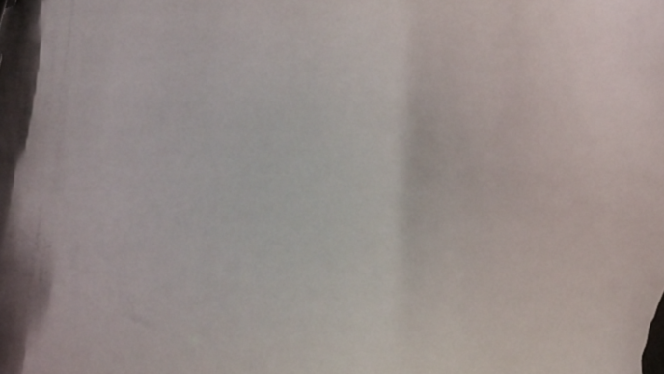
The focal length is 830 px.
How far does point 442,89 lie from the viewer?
0.820ft

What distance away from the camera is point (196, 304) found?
0.863 ft

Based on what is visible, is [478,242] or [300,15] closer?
[478,242]

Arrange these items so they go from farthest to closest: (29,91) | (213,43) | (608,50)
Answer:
(29,91)
(213,43)
(608,50)

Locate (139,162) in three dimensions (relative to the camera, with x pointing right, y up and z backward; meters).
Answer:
(-0.065, 0.008, -0.282)

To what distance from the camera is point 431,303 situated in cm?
23.8

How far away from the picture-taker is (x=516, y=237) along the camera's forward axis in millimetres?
233

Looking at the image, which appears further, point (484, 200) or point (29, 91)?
point (29, 91)

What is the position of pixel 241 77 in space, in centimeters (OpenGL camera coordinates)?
(-3.0, 3.6, -27.5)

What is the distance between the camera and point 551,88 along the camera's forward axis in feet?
0.78

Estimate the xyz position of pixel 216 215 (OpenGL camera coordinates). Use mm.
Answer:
(-37, -9, -267)

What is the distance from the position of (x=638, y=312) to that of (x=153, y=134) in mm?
162

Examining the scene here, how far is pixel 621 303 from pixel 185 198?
138 millimetres

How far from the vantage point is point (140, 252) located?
0.27 meters

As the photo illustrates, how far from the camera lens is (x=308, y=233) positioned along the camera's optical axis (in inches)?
10.04

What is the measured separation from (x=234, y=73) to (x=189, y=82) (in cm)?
1.7

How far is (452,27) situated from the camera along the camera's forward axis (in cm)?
25.3

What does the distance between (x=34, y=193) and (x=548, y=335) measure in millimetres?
182

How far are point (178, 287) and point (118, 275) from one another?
0.02 metres

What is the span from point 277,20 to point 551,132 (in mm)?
97

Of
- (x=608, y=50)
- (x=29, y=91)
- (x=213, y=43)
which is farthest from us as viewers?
(x=29, y=91)

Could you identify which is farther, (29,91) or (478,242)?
(29,91)

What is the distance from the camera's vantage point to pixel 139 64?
0.29 m
